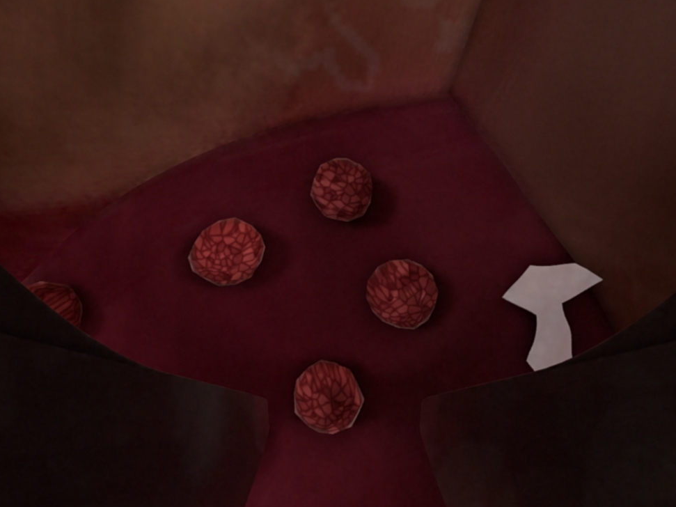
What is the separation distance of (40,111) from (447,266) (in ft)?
0.523

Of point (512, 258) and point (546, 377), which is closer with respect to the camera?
point (546, 377)

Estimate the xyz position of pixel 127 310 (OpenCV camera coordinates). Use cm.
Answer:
(-9.3, 2.5, 13.5)

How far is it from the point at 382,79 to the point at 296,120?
45 millimetres

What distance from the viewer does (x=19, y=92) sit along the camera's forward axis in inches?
3.55

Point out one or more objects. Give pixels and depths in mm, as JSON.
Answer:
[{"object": "white scrap", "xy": [564, 284], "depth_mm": 122}]

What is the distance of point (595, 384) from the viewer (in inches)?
1.27

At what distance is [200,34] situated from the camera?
0.097 m

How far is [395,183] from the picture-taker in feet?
0.481

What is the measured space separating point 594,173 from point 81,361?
6.09 inches

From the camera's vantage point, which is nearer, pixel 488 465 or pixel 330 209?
pixel 488 465

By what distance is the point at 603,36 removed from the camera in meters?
0.095

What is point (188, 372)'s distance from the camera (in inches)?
5.26

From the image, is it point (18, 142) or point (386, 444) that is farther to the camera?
point (386, 444)

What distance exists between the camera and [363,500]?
13.2cm

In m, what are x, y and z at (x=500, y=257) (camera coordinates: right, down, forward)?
(0.076, 0.002, 0.142)

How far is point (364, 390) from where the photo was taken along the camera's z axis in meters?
0.135

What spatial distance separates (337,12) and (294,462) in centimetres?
18.1
